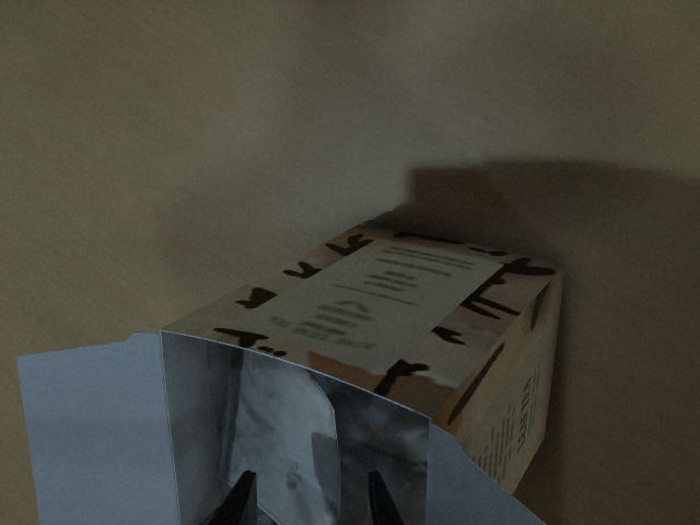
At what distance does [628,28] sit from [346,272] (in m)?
0.11

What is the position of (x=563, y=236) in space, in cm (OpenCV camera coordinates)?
(7.1, -0.8, 24.1)

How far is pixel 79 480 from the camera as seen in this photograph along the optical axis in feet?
0.71

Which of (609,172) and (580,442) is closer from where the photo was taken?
(609,172)

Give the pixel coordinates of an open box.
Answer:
(151, 399)

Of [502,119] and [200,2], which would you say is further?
[200,2]

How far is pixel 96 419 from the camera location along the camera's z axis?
20.8 centimetres

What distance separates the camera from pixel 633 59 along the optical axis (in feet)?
0.70

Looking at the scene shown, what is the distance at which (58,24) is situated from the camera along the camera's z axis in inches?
13.01

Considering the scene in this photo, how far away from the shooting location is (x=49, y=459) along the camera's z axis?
8.43 inches

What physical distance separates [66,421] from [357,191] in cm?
13.0

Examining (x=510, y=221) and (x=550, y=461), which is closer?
(x=510, y=221)

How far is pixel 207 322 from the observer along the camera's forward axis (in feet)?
0.65

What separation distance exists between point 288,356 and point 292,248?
0.419 ft

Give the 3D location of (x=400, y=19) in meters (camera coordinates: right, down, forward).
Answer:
(0.017, -0.082, 0.247)

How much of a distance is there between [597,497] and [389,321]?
124 millimetres

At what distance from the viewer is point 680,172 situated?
217 millimetres

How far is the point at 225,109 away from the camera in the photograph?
11.68 inches
